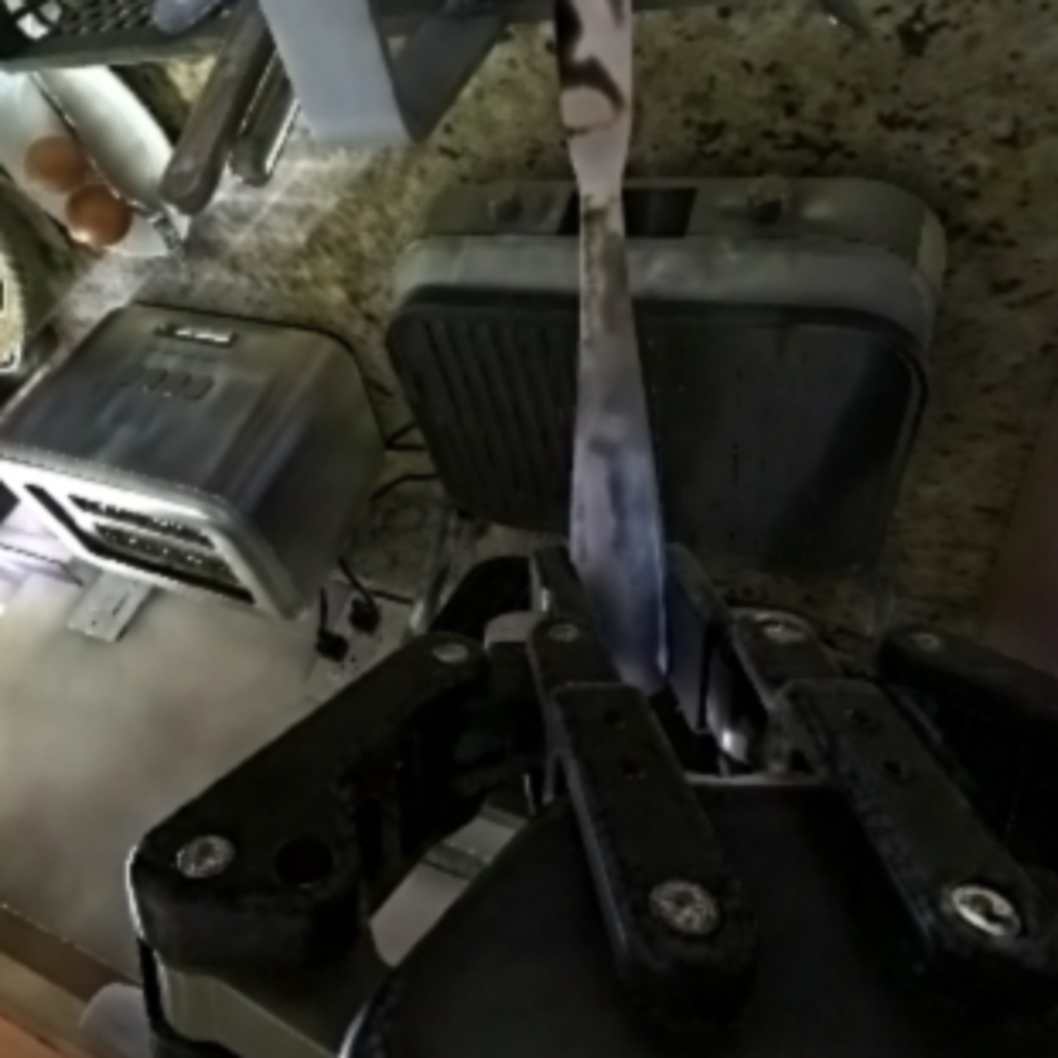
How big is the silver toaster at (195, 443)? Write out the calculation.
Physical size ≈ 28.7 cm
Opposite edges: (34, 392), (368, 498)
Size in the image = sqrt((368 - 34)^2 + (498 - 392)^2) = 350 px
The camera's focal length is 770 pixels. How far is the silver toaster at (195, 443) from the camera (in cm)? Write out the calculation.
Depth = focal length * physical size / size in the image = 770 * 28.7 / 350 = 63.1 cm
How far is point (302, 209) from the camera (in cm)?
55.3
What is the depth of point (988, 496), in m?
0.52
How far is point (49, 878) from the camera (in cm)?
65.5
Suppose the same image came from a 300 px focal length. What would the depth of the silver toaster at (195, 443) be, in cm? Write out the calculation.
Depth = focal length * physical size / size in the image = 300 * 28.7 / 350 = 24.6 cm
